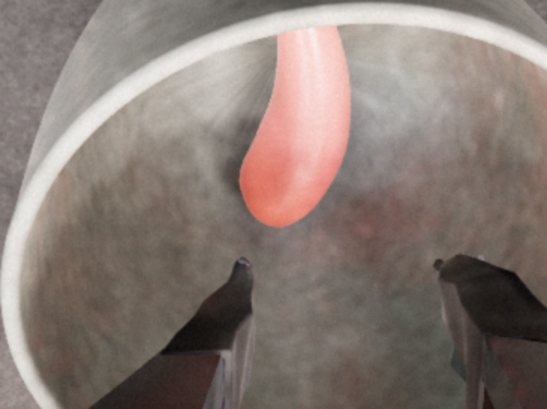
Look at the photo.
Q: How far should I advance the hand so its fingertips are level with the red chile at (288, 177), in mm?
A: That'd be 51 mm.
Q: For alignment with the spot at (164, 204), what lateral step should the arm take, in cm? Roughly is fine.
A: Just about 4 cm left.
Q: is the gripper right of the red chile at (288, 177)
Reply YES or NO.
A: YES.
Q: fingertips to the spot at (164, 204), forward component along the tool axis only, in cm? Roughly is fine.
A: Still 5 cm.
